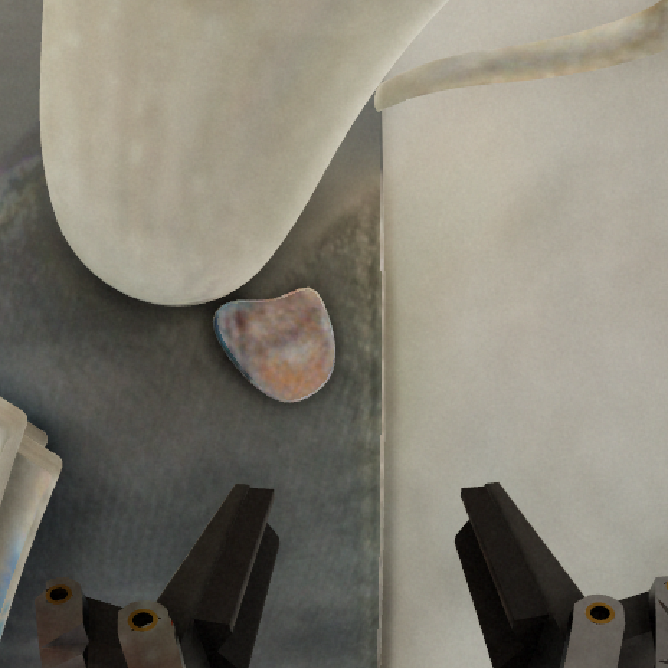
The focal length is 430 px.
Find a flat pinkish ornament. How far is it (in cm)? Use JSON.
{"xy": [295, 349], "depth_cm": 21.2}
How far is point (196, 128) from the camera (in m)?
0.069
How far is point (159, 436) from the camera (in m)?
0.177
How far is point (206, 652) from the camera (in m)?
0.065
